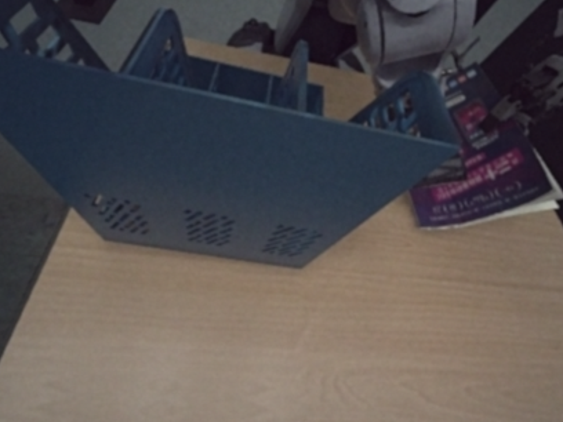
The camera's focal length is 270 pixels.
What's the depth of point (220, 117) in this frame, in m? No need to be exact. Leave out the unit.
0.13
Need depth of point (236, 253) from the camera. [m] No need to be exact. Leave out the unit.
0.34
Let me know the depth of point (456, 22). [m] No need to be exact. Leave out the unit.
0.24
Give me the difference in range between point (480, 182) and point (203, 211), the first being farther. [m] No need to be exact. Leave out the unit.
0.19
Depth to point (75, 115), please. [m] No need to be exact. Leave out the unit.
0.13
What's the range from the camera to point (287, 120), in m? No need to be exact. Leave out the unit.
0.13
